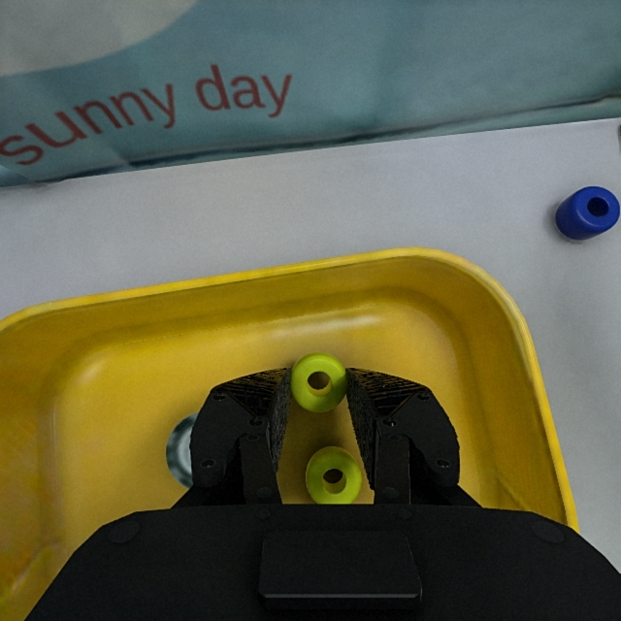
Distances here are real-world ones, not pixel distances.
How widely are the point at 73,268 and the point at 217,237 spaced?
88 mm

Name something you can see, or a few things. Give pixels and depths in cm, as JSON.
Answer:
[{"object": "lime bead", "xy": [327, 365], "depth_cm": 18.2}, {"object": "blue bead", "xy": [586, 214], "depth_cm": 21.6}]

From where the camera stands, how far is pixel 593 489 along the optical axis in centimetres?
21.1

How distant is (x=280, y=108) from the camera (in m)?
0.22

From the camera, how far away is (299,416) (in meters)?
0.21

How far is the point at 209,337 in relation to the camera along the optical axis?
0.731ft

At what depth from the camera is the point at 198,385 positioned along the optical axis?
0.22 metres

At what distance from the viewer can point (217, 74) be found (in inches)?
7.72

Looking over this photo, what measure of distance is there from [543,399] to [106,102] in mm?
249

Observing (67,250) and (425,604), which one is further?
(67,250)

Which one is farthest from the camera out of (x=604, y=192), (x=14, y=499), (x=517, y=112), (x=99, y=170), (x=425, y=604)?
(x=517, y=112)

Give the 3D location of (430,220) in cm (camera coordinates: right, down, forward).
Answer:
(7.3, -5.5, 23.7)

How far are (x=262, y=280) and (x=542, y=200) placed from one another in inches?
7.26

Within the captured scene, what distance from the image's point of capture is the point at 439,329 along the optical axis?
0.732 ft

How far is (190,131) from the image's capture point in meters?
0.23

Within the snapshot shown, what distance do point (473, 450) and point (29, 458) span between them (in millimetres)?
232

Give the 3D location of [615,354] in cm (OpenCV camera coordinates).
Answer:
(17.4, 2.5, 22.3)

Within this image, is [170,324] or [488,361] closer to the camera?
[488,361]
